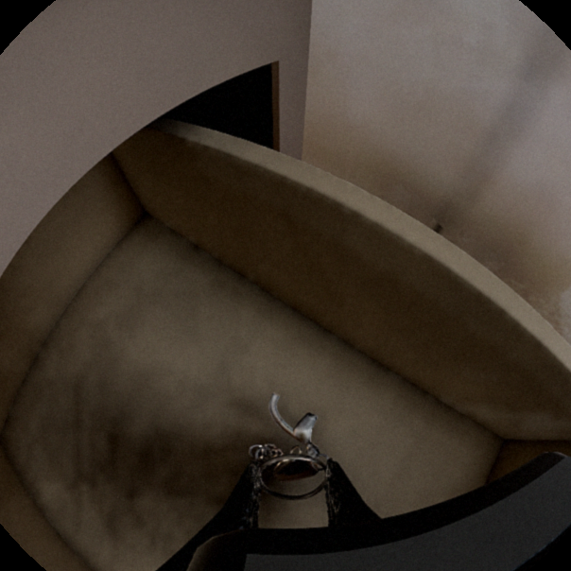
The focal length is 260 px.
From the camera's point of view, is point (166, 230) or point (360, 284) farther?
point (166, 230)

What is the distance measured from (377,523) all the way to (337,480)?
90 millimetres

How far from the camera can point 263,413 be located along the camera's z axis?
131mm

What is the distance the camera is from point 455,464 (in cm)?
11.2

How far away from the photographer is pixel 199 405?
5.20 inches

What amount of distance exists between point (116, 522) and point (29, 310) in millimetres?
163

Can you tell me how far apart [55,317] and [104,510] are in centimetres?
15.3

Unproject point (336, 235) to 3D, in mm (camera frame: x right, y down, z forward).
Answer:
(15, -15, 76)

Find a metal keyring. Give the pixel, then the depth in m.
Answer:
(306, 463), 0.097 m

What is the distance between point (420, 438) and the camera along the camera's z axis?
122 millimetres

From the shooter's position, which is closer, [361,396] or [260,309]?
[361,396]

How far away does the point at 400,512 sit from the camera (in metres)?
0.101

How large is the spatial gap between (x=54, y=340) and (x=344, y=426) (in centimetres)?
22.4

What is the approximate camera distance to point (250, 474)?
82mm

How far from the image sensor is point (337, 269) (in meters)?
0.091

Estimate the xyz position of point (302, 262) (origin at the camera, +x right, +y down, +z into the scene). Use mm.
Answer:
(7, -9, 103)

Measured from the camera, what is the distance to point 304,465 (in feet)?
0.319
